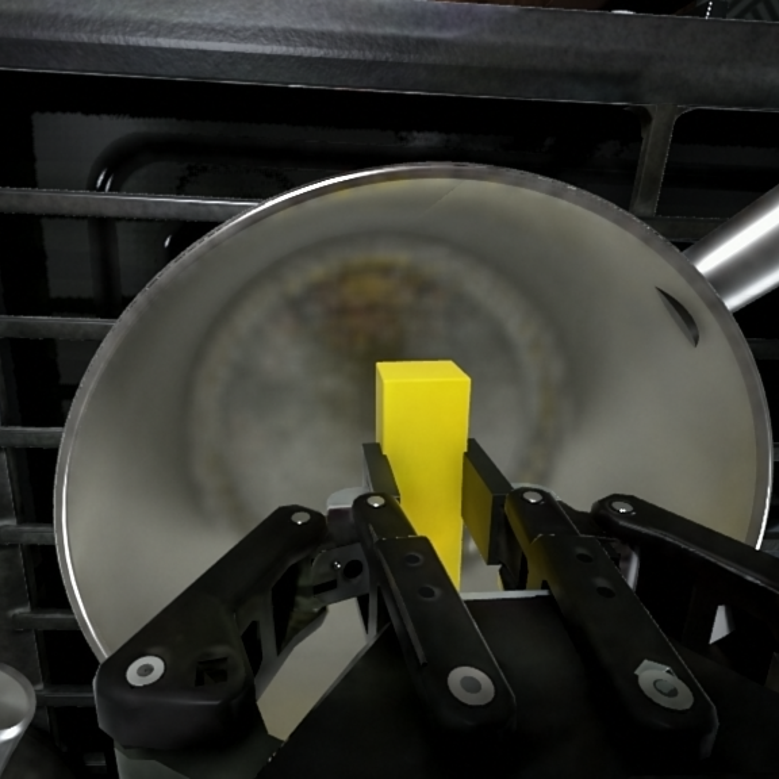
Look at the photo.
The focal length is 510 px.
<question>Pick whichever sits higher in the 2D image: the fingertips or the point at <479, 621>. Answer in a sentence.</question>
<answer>The fingertips are higher in the 2D image.</answer>
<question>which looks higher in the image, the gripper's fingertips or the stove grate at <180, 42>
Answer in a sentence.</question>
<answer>In the image, the stove grate at <180, 42> appears higher than the gripper's fingertips.</answer>
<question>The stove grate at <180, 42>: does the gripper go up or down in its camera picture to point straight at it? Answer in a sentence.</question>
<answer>That's a move up.</answer>
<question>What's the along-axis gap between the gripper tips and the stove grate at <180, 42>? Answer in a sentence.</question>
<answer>It's 6.3 cm.</answer>
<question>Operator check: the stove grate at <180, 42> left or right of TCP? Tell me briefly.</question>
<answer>Should be left.</answer>
